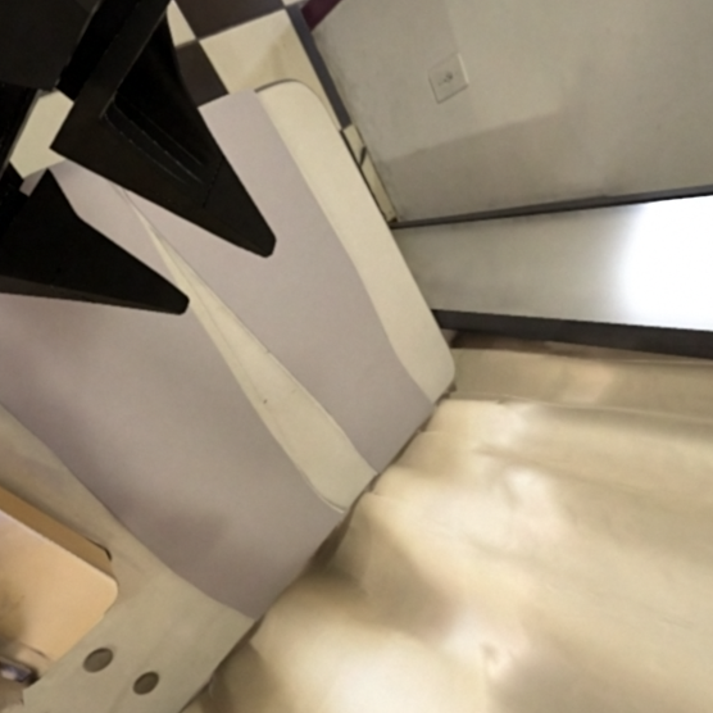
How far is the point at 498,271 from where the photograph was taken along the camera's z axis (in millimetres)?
1015

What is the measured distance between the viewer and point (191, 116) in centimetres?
16.8

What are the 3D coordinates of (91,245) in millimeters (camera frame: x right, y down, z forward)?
(-117, -44, 225)

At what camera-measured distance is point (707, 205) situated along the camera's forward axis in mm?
818

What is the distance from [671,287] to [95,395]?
866 mm

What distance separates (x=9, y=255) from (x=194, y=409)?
342 millimetres

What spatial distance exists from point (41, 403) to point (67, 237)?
0.305 m

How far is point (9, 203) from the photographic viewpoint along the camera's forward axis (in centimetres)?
21.5

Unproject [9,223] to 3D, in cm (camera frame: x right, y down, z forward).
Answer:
(-14.0, -4.8, 21.2)

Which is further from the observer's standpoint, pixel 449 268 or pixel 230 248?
pixel 449 268

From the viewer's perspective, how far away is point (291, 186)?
0.611 meters

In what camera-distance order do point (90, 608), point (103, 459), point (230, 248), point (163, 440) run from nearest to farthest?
point (90, 608) → point (103, 459) → point (163, 440) → point (230, 248)

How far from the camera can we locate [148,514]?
48.5cm

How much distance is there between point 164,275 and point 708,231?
0.925m

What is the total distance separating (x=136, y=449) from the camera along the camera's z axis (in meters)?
0.487

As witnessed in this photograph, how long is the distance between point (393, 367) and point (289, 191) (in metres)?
0.285

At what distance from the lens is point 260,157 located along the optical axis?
23.26 inches

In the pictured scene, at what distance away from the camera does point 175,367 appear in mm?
517

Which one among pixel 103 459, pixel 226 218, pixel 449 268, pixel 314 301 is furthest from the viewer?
pixel 449 268

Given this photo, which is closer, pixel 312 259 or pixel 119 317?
pixel 119 317

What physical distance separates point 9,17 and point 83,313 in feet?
1.357

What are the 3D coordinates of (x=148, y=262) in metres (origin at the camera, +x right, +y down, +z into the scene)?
(-0.214, -0.086, 0.514)

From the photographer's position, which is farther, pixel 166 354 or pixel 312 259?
pixel 312 259
